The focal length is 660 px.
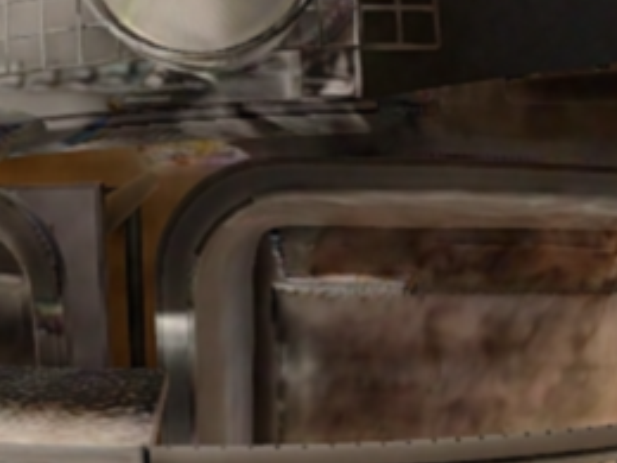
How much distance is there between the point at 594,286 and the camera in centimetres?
49.6

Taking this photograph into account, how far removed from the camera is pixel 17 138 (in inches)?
12.66

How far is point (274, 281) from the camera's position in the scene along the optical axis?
486 millimetres

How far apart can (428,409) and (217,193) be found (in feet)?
0.919

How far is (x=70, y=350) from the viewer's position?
13.59 inches

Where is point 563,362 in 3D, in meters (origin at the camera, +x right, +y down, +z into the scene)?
(0.209, 0.102, 0.505)

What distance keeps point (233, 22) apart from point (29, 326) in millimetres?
287

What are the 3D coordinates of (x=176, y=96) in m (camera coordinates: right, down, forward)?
(-0.089, -0.094, 0.443)

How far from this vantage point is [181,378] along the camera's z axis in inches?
12.01

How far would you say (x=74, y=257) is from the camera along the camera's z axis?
503mm

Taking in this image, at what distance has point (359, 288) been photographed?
1.545ft

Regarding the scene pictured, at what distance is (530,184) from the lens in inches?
12.26

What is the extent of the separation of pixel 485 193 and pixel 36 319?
9.42 inches

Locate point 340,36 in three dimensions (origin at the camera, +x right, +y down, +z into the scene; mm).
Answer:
(22, -126, 416)

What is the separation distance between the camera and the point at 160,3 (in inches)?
13.21
